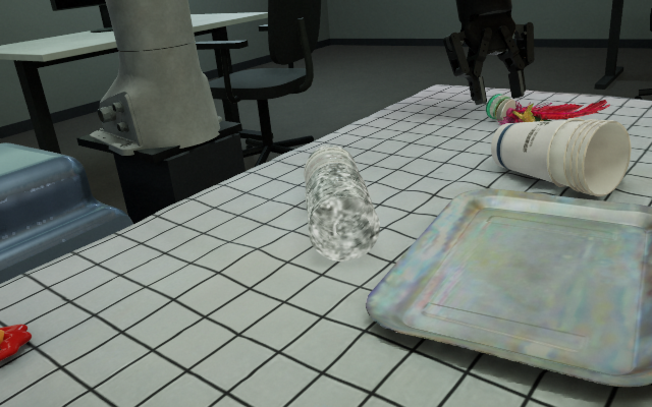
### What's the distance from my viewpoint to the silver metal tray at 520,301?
The depth is 407mm.

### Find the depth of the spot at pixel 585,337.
The camera is 364mm from the spot at pixel 585,337.

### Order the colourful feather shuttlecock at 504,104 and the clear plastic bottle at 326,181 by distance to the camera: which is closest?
The clear plastic bottle is closer to the camera.

